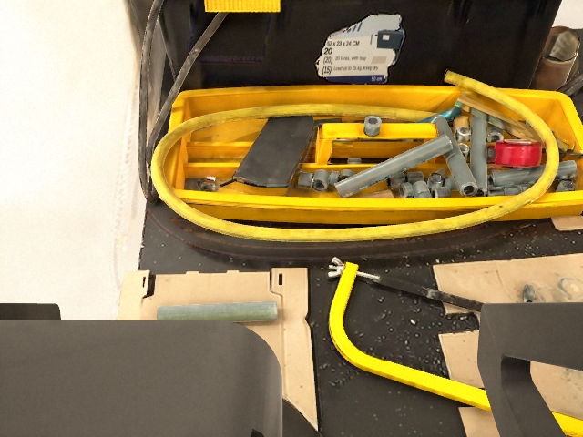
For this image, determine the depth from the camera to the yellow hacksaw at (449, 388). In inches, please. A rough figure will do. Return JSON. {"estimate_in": 23}
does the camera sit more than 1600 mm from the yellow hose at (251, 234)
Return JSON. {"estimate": false}
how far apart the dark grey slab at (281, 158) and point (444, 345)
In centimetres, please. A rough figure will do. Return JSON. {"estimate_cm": 28}
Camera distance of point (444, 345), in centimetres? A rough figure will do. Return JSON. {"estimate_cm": 62}
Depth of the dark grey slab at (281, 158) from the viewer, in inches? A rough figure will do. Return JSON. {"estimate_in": 30}
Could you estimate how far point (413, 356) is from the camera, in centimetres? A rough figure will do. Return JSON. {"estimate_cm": 62}
